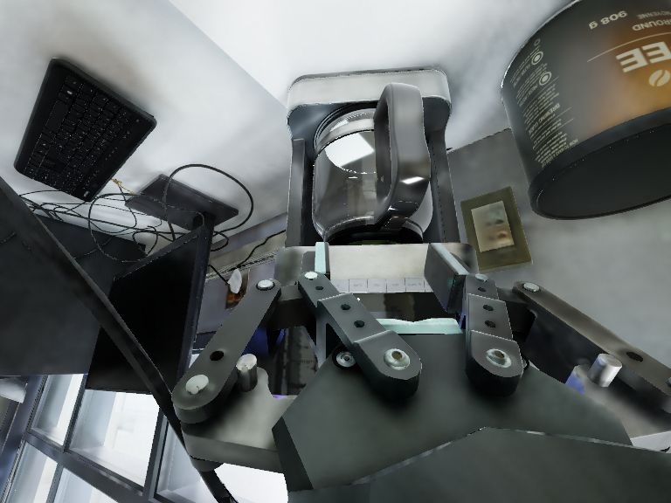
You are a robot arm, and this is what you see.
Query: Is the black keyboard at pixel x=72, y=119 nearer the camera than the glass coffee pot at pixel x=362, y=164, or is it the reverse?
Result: glass coffee pot
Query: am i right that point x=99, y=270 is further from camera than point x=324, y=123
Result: yes
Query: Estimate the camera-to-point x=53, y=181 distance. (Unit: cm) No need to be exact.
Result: 72
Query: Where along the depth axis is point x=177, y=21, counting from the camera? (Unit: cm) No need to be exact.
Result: 41
